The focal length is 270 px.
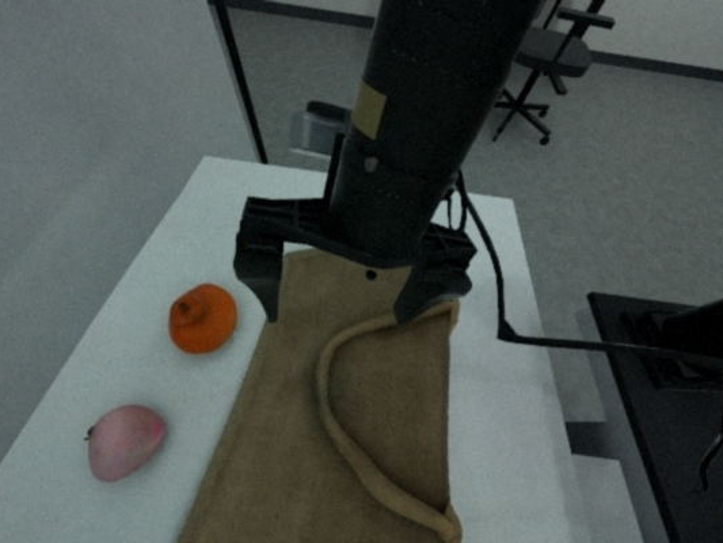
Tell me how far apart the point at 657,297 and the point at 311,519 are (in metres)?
1.899

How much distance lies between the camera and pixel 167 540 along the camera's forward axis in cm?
26.8

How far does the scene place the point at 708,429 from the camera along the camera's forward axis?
28.2 centimetres

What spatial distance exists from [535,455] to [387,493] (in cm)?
23.2

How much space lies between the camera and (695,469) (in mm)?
263

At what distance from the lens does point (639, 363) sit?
1.026 ft

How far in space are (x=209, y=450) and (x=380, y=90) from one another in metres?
0.386

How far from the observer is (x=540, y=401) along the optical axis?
357 mm

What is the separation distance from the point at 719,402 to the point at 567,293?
1.190 metres

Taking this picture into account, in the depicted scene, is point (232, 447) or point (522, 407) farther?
point (522, 407)

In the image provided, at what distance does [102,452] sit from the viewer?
0.840 feet

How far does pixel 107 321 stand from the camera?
368 millimetres

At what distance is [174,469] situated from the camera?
29.5cm

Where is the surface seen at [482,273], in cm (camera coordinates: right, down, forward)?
(20.5, 0.4, 45.0)

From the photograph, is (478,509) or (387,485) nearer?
(387,485)

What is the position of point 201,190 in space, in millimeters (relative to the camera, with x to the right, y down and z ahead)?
(-294, -149, 494)

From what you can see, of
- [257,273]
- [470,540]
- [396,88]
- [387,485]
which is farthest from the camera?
[470,540]
